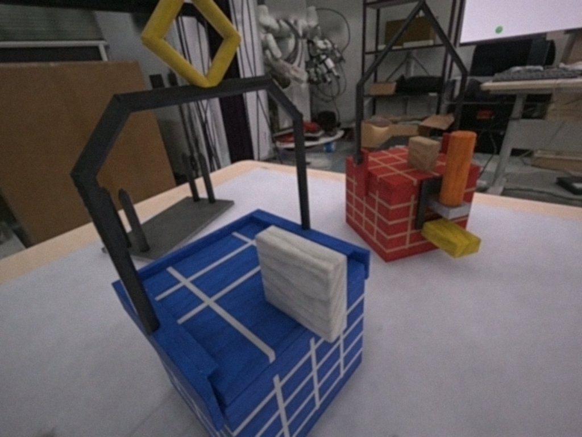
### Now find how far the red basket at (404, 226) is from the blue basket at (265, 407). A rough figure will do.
It comes to 0.16 m.

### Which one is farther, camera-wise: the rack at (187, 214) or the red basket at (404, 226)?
Looks like the rack.

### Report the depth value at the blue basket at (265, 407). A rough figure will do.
Approximately 0.09 m.

